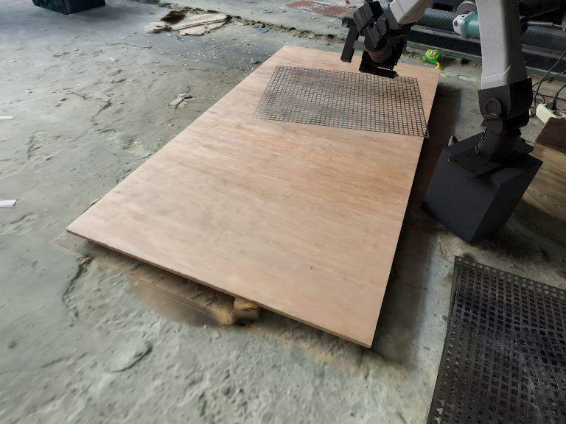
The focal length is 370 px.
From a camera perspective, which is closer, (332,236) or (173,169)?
(332,236)

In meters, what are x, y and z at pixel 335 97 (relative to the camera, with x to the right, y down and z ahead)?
(0.174, -0.383, 1.257)

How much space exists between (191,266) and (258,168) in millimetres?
338

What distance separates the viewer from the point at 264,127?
1.10 meters

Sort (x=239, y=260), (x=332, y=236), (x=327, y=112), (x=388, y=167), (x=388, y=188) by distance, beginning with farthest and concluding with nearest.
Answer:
(x=327, y=112), (x=388, y=167), (x=388, y=188), (x=332, y=236), (x=239, y=260)

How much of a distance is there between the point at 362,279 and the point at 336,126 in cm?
56.4

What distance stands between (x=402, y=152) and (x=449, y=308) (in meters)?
0.46

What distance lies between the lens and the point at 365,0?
2280mm

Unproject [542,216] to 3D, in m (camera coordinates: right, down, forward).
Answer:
(0.588, 0.011, 0.867)

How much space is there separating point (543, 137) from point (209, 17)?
1.69 metres

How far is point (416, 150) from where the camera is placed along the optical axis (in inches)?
40.58

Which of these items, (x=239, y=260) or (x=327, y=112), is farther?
(x=327, y=112)

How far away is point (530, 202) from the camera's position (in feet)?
2.90

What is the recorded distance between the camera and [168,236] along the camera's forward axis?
2.499 feet

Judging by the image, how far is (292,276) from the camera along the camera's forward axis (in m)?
0.70

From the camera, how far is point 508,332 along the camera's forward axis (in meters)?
0.66

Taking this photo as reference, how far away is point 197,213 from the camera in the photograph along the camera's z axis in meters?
0.82

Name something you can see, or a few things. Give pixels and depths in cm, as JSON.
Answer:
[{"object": "torn scrap", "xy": [178, 20], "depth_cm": 192.0}, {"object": "plywood board", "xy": [243, 206], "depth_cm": 83.8}, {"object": "small tan block", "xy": [247, 312], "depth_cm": 66.1}, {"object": "reddish-brown rectangular panel", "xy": [328, 9], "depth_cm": 212.1}]
